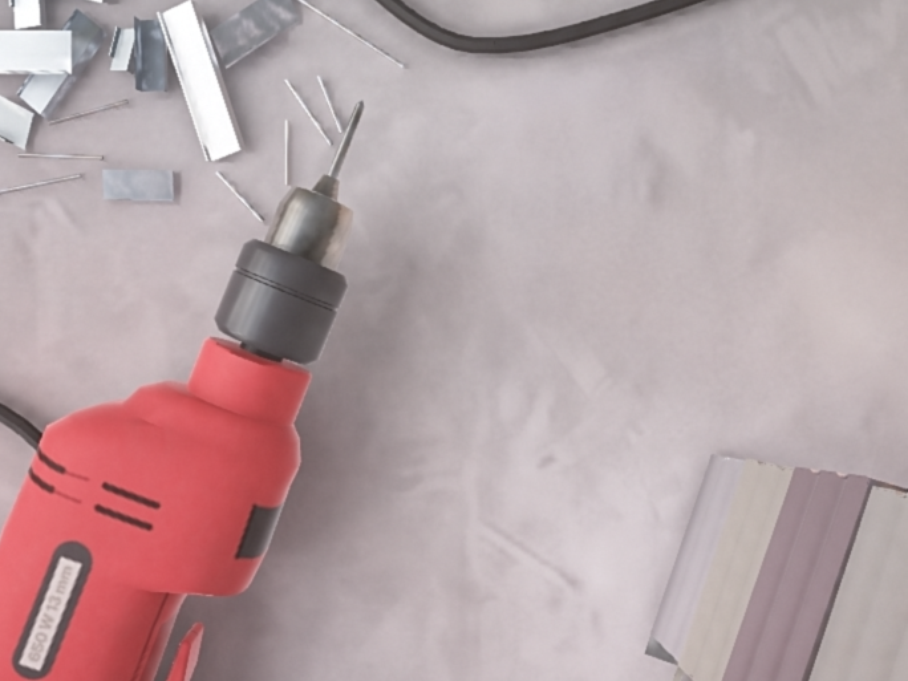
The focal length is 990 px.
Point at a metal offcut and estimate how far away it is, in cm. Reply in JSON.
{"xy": [203, 101], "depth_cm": 38.8}
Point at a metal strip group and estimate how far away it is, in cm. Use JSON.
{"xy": [838, 499], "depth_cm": 25.6}
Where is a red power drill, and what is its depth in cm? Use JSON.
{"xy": [121, 487], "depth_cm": 31.9}
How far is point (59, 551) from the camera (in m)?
0.320
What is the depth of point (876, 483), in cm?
24.1
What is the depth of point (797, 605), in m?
0.258
